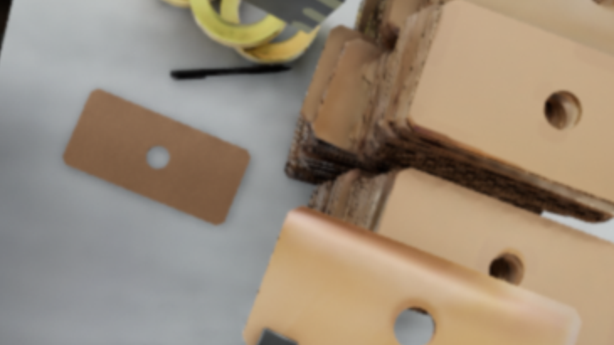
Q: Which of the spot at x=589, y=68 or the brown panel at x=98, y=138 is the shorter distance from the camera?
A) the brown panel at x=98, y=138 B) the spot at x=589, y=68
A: B
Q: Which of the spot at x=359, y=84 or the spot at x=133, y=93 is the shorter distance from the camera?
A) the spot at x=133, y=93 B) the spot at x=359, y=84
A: B
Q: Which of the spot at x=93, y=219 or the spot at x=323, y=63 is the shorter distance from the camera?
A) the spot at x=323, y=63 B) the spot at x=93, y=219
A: A
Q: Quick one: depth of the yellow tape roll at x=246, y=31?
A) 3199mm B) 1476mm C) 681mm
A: C
